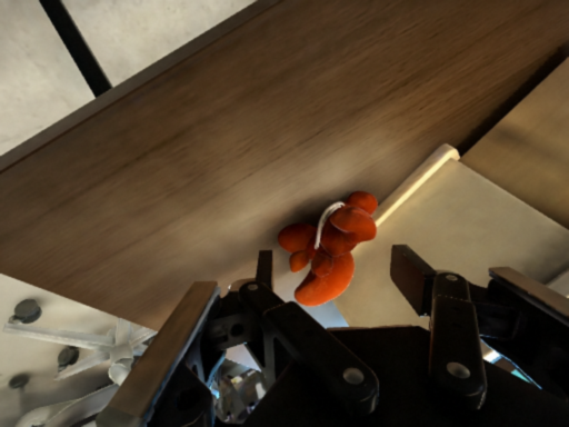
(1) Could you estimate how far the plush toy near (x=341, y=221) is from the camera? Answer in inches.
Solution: Depth: 6.0 in.
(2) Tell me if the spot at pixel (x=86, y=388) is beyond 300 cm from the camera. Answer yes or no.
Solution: No.
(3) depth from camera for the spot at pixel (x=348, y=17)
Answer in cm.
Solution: Its depth is about 11.9 cm.
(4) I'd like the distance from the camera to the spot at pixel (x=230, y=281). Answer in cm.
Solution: 20.2 cm, roughly.
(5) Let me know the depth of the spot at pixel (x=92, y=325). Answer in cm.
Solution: It's roughly 117.8 cm from the lens.
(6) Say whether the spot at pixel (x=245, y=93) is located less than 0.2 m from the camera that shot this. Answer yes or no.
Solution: Yes.
